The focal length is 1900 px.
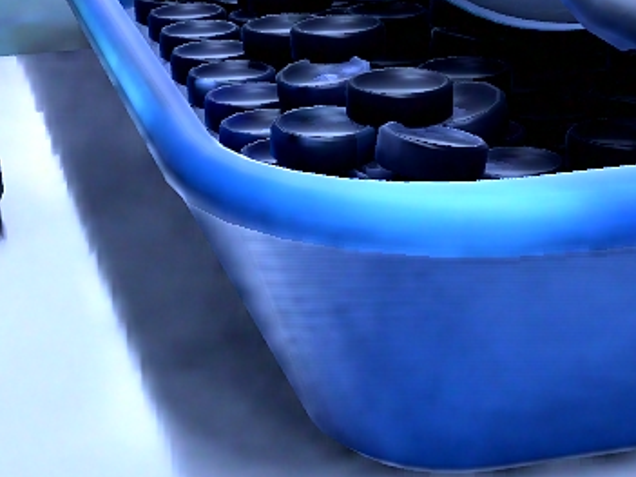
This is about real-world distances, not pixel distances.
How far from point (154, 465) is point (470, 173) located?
3.20 inches

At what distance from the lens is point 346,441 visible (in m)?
0.207

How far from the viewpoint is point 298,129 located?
11.21 inches

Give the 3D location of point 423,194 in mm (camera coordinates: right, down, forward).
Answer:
(10, -4, 179)

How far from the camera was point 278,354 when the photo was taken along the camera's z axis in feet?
0.731

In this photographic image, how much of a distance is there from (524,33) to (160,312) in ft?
0.404

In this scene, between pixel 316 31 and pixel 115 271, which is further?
pixel 316 31

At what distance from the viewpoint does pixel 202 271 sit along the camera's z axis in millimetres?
270

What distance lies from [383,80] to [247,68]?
0.060 meters

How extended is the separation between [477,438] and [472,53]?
139 millimetres

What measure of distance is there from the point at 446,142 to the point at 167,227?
45mm

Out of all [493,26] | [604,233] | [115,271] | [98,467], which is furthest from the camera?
[493,26]

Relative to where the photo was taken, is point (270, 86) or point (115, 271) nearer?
point (115, 271)

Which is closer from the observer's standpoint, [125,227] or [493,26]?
[125,227]

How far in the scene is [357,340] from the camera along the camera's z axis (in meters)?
0.196

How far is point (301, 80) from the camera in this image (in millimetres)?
314

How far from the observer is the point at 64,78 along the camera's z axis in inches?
14.82

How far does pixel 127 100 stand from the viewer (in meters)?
0.229

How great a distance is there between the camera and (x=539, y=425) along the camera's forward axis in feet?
0.661

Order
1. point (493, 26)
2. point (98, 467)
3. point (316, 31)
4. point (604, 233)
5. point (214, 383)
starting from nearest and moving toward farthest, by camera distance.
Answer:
point (604, 233)
point (98, 467)
point (214, 383)
point (316, 31)
point (493, 26)

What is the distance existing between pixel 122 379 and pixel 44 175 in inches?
3.50

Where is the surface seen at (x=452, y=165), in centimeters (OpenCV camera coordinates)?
(1.9, -1.0, 27.2)

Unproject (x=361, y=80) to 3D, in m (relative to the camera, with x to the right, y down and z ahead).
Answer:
(0.007, -0.024, 0.291)
